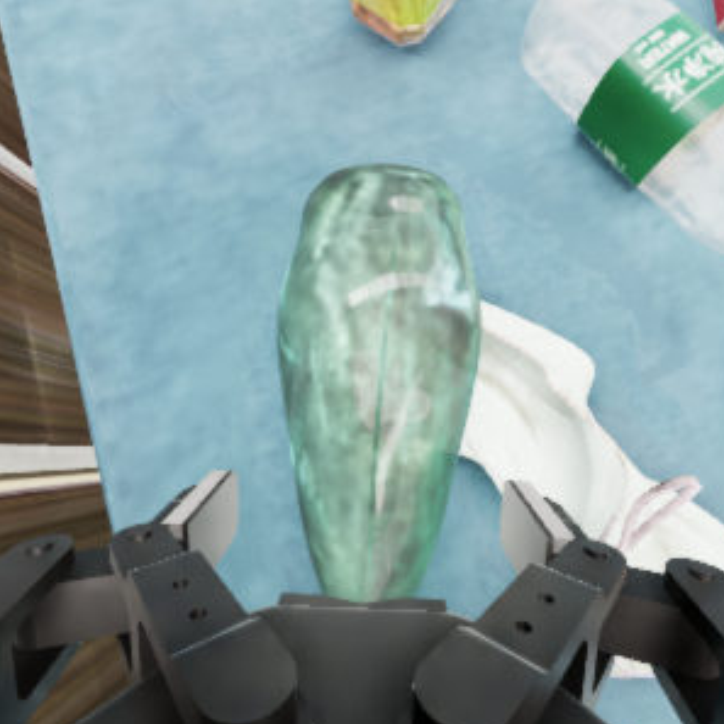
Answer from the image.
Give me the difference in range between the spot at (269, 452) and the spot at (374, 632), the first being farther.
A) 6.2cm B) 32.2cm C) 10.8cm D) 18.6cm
D) 18.6cm

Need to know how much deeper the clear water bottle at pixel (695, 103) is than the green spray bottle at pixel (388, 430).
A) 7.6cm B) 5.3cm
B) 5.3cm

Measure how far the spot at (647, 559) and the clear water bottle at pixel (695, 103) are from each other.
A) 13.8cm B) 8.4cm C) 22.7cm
C) 22.7cm

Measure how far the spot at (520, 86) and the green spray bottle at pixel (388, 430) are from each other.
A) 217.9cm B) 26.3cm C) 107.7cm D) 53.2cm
B) 26.3cm

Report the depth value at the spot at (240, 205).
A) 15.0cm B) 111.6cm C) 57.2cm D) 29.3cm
D) 29.3cm

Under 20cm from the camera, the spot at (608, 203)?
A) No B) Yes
A) No

